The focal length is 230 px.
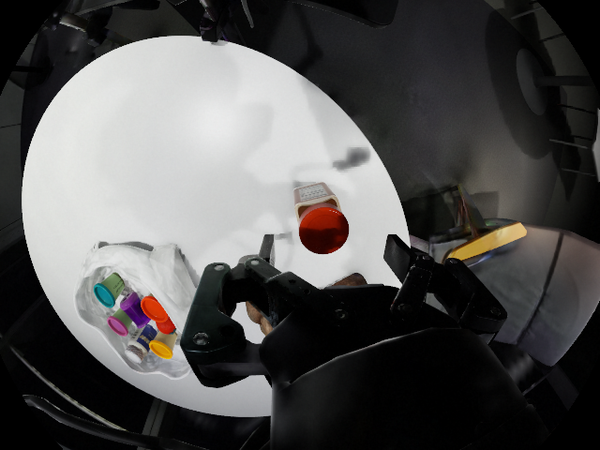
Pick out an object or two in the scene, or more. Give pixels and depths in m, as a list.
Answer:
- teal lid play dough tub [116,287]: 0.296 m

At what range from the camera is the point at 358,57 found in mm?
795

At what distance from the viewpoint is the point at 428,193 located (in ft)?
3.466

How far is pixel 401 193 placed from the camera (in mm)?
1051

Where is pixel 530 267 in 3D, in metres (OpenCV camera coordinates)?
(0.946, 0.175, 0.565)

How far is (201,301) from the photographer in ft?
0.274

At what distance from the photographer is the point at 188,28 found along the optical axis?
2.240ft

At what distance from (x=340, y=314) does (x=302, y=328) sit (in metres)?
0.015

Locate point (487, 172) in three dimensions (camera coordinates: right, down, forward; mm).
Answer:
(1153, -325, 1015)

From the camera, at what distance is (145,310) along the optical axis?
0.286 meters

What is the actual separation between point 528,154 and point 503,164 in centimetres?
35.1

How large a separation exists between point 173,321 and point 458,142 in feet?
4.520

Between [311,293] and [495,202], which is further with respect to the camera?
[495,202]

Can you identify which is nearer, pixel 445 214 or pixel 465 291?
pixel 465 291

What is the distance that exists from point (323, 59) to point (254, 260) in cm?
101.7

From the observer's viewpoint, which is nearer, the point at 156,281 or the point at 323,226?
the point at 323,226

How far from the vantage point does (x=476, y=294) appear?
0.083 metres

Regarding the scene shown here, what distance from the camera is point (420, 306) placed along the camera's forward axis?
77 mm
